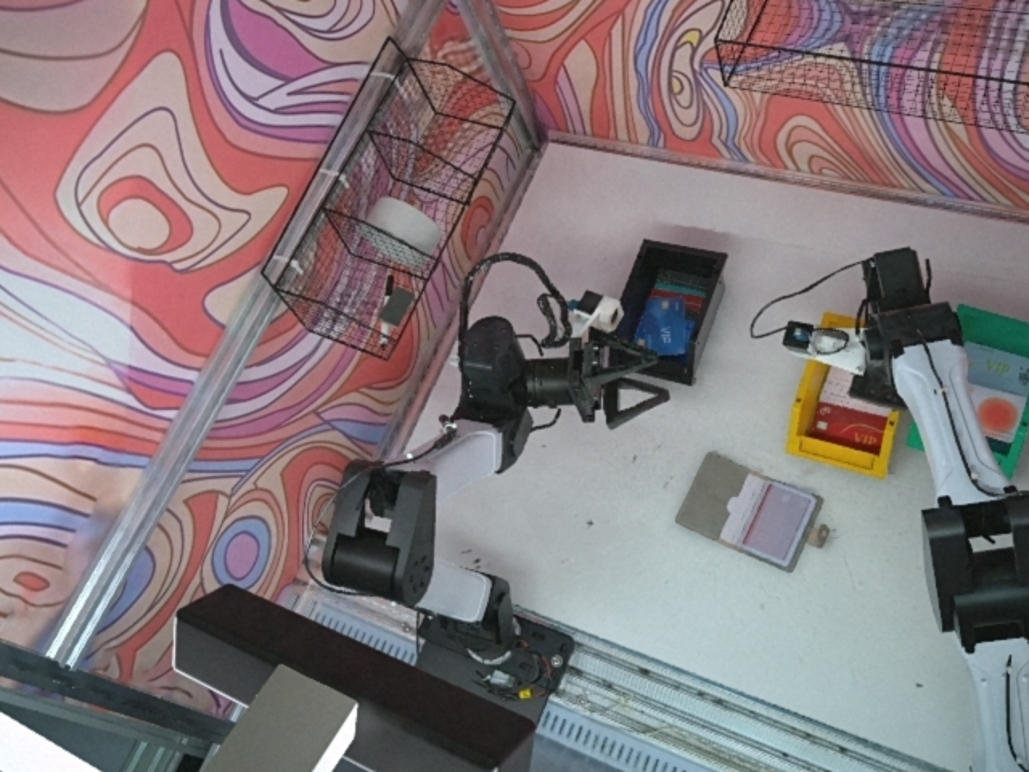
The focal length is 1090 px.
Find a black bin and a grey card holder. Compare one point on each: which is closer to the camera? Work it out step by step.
Black bin: at (684, 259), depth ≈ 150.0 cm
Grey card holder: at (778, 534), depth ≈ 132.7 cm
Depths: 132.7 < 150.0
Closer: grey card holder
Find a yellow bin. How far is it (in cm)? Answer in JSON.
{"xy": [815, 375], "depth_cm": 137.0}
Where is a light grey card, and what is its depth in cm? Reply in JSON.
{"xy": [1000, 378], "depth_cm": 133.5}
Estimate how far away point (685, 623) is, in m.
1.331
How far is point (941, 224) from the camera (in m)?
1.475
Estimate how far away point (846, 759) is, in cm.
121.2
